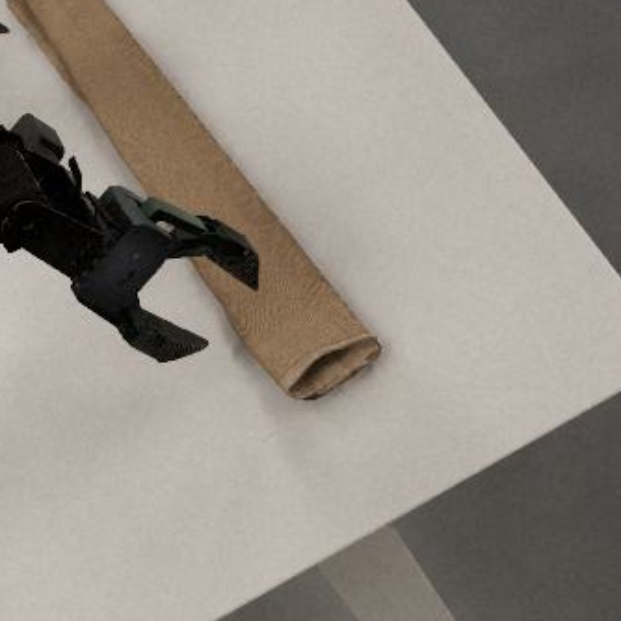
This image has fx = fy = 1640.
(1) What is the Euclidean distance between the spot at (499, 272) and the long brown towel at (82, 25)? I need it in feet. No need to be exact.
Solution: 2 feet.
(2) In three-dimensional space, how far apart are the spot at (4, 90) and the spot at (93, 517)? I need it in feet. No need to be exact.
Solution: 2 feet.
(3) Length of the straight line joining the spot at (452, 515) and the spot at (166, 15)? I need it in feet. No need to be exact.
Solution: 3 feet.
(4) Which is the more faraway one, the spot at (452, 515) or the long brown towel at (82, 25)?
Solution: The spot at (452, 515).
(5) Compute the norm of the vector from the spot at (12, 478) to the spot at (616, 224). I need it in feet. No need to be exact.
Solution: 4 feet.
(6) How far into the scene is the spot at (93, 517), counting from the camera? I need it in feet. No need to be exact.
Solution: 5 feet.
